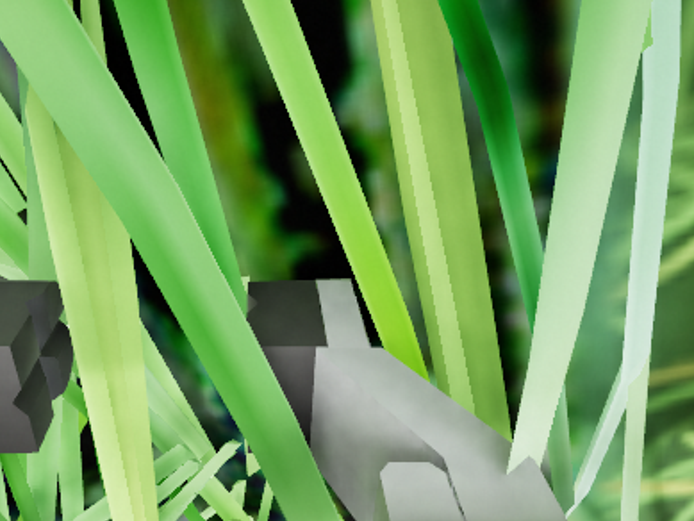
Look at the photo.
the camera and the spot at <82, 275> more than 9.1 cm apart? Answer yes or no.
no
Looking at this photo, what's the depth of the spot at <487, 231> (cm)?
8.1 cm
Give me the depth of the spot at <65, 266>. (in cm)
7.1 cm
Depth estimate for the spot at <689, 165>, please. (in cm)
7.9 cm
Camera distance of the spot at <314, 350> (cm)?
6.4 cm
camera to the spot at <243, 191> distance pls
(in cm)
7.6 cm
Report the depth value at the spot at <671, 197>. (in cm)
8.1 cm
